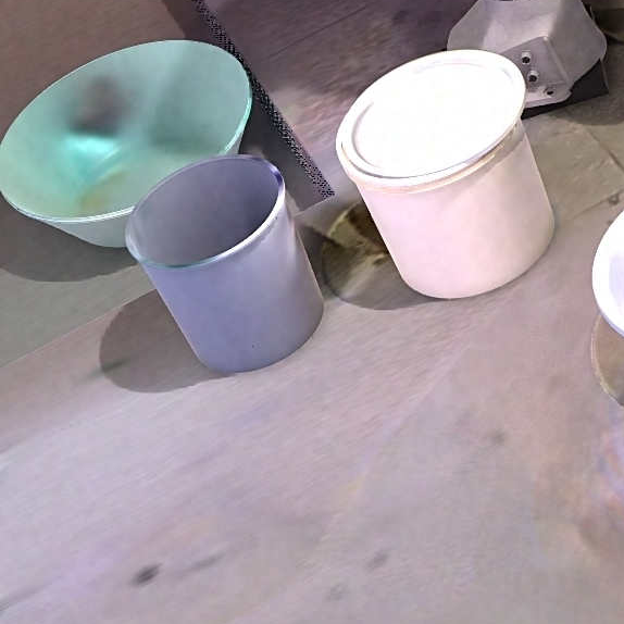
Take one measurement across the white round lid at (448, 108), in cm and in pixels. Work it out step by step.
Actual span ≈ 23.0 cm
Opposite edges: (341, 140), (525, 86)
Span in the image = √((525 − 341)² + (140 − 86)²) = 192 px
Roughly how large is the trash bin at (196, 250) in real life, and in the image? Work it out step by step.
Actual span ≈ 26.2 cm
Opposite edges: (189, 165), (257, 369)
Span in the image = √((257 − 189)² + (369 − 165)²) = 215 px
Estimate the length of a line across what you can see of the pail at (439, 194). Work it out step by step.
Actual span ≈ 20.5 cm
Opposite edges: (372, 218), (535, 162)
Span in the image = √((535 − 372)² + (218 − 162)²) = 172 px
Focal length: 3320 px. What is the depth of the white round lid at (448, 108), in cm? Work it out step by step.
Distance from the camera = focal length × actual span ÷ span in the image = 3320 × 23.0 ÷ 192 = 397.7 cm
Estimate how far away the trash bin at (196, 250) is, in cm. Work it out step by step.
Distance from the camera = focal length × actual span ÷ span in the image = 3320 × 26.2 ÷ 215 = 404.6 cm
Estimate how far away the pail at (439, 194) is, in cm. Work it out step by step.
Distance from the camera = focal length × actual span ÷ span in the image = 3320 × 20.5 ÷ 172 = 395.7 cm
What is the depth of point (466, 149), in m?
3.87
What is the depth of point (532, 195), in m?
3.95
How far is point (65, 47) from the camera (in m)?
4.86
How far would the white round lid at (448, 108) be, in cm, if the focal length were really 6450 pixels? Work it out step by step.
Distance from the camera = focal length × actual span ÷ span in the image = 6450 × 23.0 ÷ 192 = 772.7 cm
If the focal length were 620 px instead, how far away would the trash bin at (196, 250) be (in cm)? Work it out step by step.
Distance from the camera = focal length × actual span ÷ span in the image = 620 × 26.2 ÷ 215 = 75.6 cm
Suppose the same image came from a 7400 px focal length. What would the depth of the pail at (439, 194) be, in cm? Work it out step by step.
Distance from the camera = focal length × actual span ÷ span in the image = 7400 × 20.5 ÷ 172 = 882.0 cm
